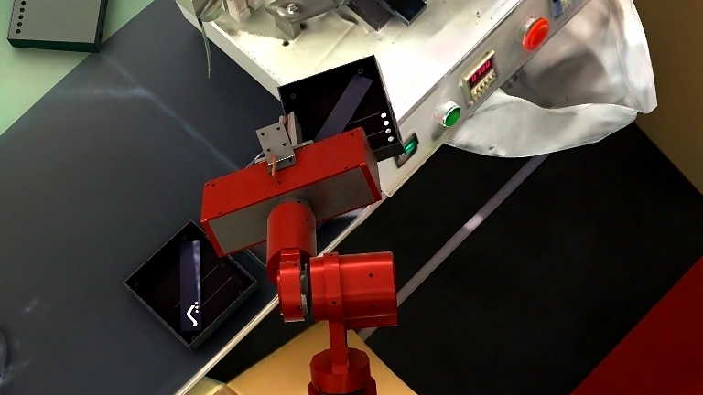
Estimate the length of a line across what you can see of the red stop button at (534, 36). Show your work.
Physical span ≈ 4.1 cm
Edge pixels: (527, 51), (544, 18)
Span in the image = √((544 − 527)² + (51 − 18)²) = 37 px
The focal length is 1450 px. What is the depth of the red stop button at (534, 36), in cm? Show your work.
Distance = focal length × physical span ÷ span in the image = 1450 × 4.1 ÷ 37 = 160.7 cm
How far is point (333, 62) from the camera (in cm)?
159.6
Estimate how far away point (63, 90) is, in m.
1.731
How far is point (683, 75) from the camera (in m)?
2.229
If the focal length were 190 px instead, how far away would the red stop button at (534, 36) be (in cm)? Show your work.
Distance = focal length × physical span ÷ span in the image = 190 × 4.1 ÷ 37 = 21.1 cm
